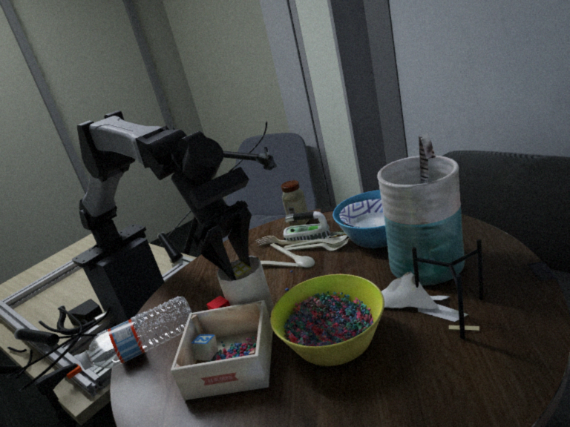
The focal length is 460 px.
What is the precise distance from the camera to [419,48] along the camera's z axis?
2205 millimetres

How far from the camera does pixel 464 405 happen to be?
22.37 inches

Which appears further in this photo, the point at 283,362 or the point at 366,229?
the point at 366,229

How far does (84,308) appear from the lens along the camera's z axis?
139.8 cm

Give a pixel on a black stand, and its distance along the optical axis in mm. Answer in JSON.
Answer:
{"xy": [481, 295], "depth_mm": 726}

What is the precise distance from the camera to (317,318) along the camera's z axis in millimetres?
739

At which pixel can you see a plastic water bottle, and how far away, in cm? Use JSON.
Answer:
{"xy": [156, 319], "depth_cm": 79.4}

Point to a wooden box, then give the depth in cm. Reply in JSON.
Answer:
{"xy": [220, 380], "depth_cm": 66.5}

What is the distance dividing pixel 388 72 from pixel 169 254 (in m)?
1.519

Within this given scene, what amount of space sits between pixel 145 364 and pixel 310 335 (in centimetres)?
29.4

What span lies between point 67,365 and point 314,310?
74.6 centimetres

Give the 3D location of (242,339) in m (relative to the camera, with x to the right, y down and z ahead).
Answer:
(-0.072, 0.213, 0.771)

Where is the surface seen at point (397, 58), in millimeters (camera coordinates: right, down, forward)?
(568, -782, 2315)

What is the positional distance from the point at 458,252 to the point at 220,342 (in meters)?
0.433

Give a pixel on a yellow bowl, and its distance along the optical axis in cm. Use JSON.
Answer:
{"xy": [329, 353], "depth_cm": 63.6}

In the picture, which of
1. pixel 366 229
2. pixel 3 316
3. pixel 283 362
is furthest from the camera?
pixel 3 316

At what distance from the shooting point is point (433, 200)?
722 mm

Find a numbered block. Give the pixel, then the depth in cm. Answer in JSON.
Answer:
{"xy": [205, 352], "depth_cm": 73.1}

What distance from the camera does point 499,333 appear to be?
0.661 metres

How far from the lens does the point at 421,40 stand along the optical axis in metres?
2.181

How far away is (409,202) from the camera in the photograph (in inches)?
28.72

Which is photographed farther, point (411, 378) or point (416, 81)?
point (416, 81)
